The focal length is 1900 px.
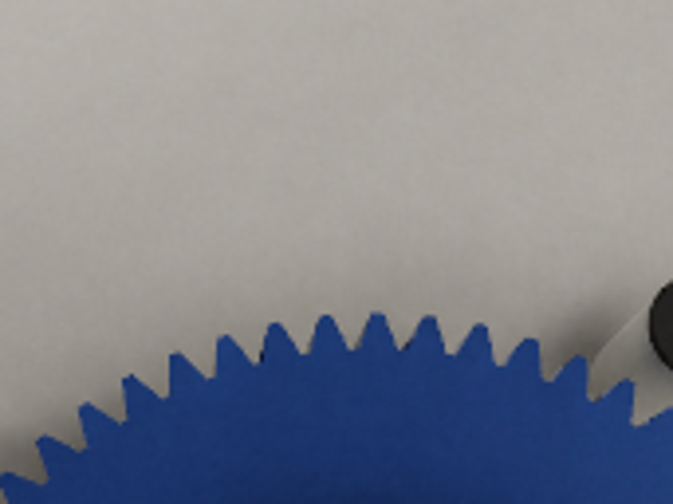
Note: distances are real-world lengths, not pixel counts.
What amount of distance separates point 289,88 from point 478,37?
0.053 feet

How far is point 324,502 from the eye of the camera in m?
0.117

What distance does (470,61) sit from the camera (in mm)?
155

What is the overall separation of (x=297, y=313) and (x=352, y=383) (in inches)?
1.16

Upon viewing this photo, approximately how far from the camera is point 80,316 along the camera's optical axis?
146 mm

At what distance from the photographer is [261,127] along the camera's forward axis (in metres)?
0.152

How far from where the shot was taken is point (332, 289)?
0.148 meters

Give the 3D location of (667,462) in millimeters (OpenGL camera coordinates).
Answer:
(20, -13, -119)

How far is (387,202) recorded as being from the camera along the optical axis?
0.151 metres

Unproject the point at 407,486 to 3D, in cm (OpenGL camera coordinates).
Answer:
(0.4, -1.4, -11.8)

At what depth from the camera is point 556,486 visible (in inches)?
4.66

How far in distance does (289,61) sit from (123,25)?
0.54 inches

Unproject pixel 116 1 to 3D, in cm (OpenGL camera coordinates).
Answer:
(-1.8, 2.0, -15.3)

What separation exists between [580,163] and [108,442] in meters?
0.053

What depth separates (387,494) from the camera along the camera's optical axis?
117 mm

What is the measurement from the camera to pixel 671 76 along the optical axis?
156 millimetres
